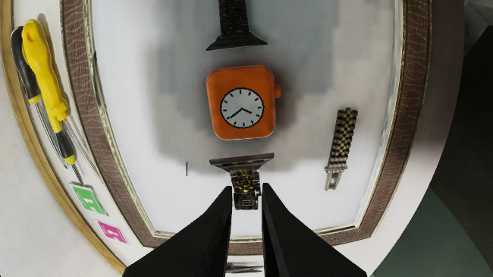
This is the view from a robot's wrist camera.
[INFO] move to the orange watch near 243,96 in tool frame (metres; use signs: + is left and down and forward): 0.002, -0.051, 0.015
[INFO] horizontal and vertical TCP correction for the green wipe packet near 87,203 (metres; use signs: + is left and down): 0.181, 0.072
[INFO] up-down alignment to the yellow screwdriver near 34,32, tool frame (metres; use signs: + is down): -0.108
[INFO] the green wipe packet near 87,203 depth (from camera) (metres): 0.164
[INFO] approach-axis distance from the fingertips to the yellow screwdriver near 34,32 (metres): 0.016
